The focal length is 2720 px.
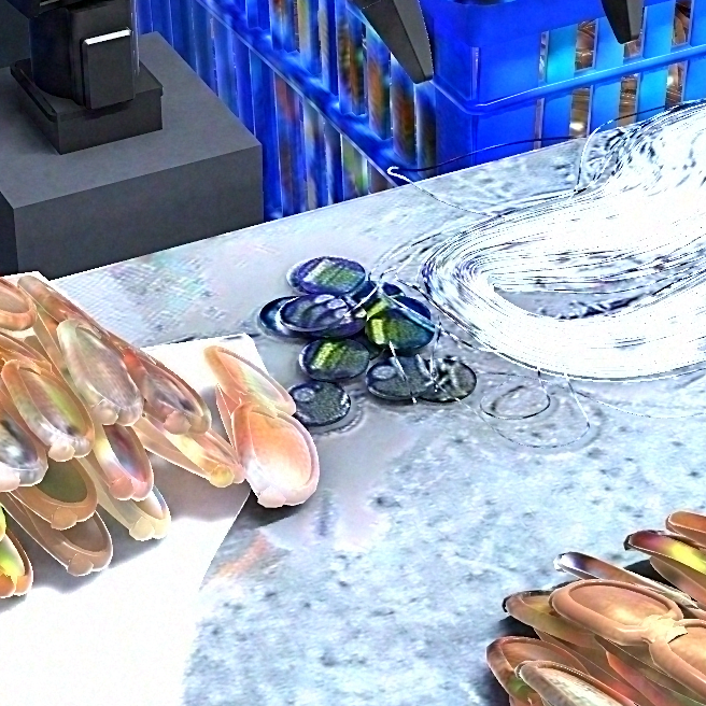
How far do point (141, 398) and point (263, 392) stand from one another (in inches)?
3.56

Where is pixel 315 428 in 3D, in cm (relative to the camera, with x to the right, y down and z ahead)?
(-1.7, 3.4, 122.8)

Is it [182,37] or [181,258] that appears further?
[182,37]

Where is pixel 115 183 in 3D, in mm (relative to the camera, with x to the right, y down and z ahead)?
(-123, -88, 1405)

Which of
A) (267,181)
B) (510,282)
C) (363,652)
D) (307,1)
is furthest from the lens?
(267,181)

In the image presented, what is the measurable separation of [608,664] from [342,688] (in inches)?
4.17

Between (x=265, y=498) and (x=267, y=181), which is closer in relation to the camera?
(x=265, y=498)

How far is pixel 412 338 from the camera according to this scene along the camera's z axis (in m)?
1.27

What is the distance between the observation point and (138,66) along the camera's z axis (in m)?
1.44

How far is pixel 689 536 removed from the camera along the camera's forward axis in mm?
1116

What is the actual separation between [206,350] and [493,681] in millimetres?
226

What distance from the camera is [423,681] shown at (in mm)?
1091

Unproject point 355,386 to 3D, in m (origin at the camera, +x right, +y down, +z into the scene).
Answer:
(0.001, 0.016, 1.254)

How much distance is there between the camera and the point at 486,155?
1.45 metres

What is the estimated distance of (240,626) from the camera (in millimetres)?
1118

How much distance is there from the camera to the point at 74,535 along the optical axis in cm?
113.2

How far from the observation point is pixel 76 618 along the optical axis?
1.12 metres

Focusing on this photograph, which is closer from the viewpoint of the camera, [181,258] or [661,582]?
[661,582]

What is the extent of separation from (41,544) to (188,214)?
342 mm

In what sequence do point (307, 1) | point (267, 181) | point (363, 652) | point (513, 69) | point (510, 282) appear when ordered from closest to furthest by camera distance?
point (363, 652), point (510, 282), point (513, 69), point (307, 1), point (267, 181)

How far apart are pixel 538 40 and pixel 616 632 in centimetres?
45.5

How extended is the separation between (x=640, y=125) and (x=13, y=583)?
0.49m

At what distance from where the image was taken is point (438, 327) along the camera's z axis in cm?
127.6
